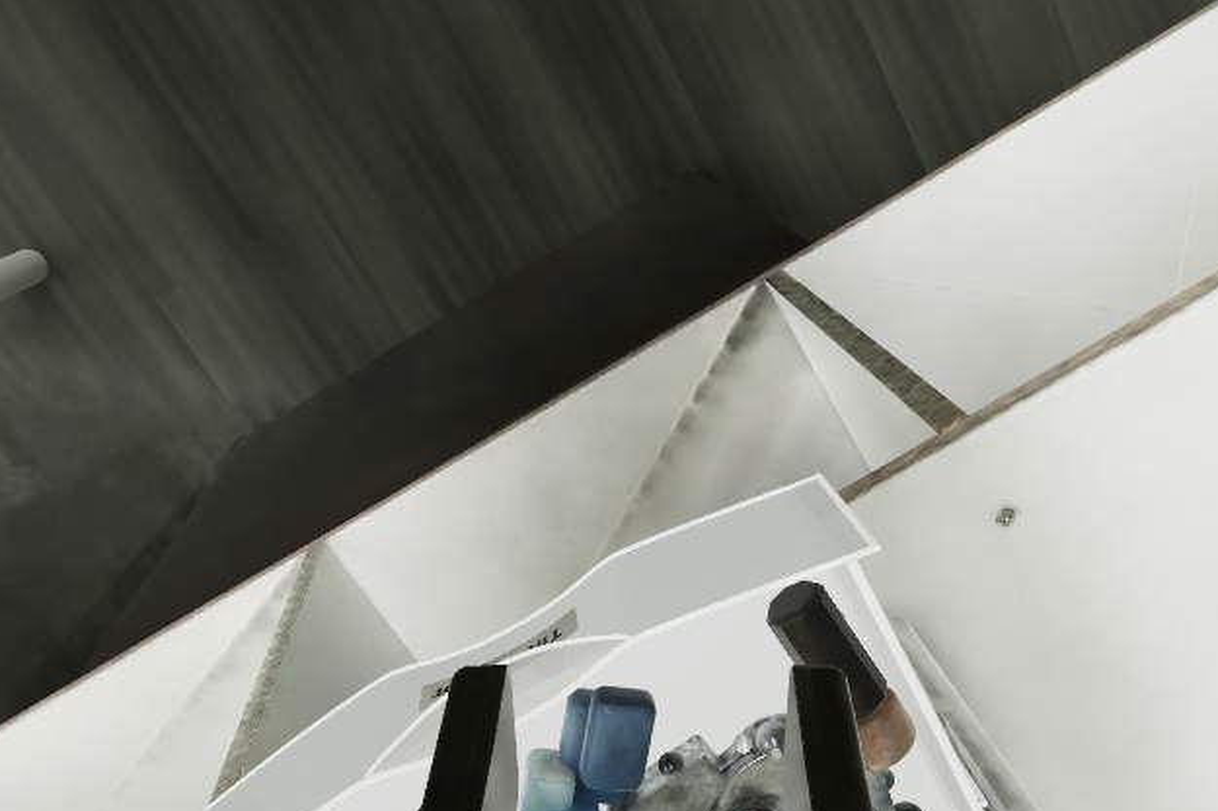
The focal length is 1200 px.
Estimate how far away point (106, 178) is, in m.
1.111
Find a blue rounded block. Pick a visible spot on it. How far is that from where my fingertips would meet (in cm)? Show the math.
Where the fingertips would meet: pixel (650, 721), depth ≈ 14.4 cm
Blue rounded block: pixel (573, 782), depth ≈ 26.6 cm
Forward = object depth - fingertip depth = 26.6 - 14.4 = 12.2 cm
Right of the fingertips ≈ -1.9 cm
Down from the fingertips ≈ 3.8 cm
Distance = √(forward² + right² + down²) = √(12.2² + (-1.9)² + 3.8²) = 12.9 cm
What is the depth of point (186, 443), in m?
1.204
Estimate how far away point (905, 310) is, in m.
0.690
